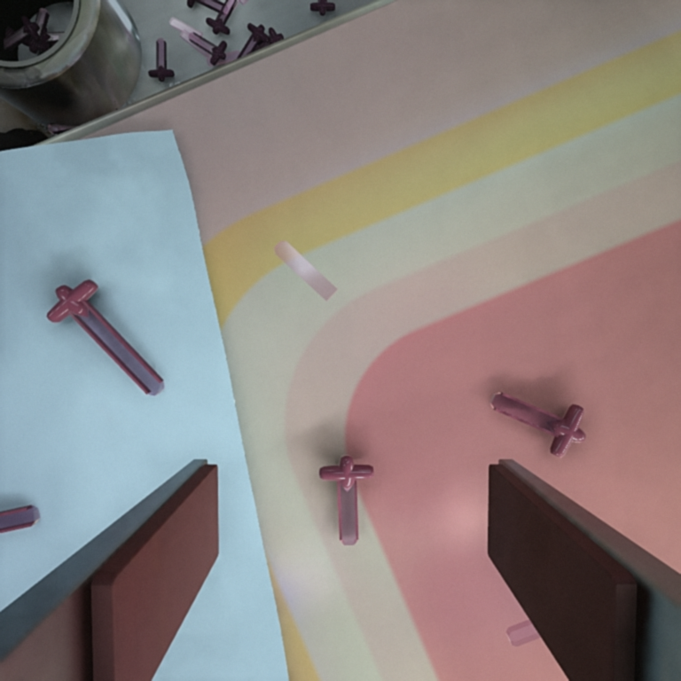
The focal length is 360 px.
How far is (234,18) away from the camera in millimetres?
262

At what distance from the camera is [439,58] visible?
119 millimetres

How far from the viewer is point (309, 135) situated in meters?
0.120

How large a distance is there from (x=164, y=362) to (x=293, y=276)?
5.1 cm

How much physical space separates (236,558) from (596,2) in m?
0.220

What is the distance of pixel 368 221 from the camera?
0.121 m

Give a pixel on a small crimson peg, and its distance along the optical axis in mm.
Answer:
(24, 519), 119 mm

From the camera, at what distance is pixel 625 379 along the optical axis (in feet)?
0.401

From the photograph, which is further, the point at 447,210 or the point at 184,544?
the point at 447,210

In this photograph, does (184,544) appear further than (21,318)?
No

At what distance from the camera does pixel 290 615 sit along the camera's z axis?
0.126 m

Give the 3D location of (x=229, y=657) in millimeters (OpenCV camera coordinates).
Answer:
(-38, 109, 125)

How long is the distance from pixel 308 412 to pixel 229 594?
0.224ft

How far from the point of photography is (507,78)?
0.390 ft

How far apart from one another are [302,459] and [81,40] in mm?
280

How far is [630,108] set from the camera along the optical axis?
0.391 feet

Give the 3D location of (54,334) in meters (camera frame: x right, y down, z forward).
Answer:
(-0.095, -0.002, 0.120)
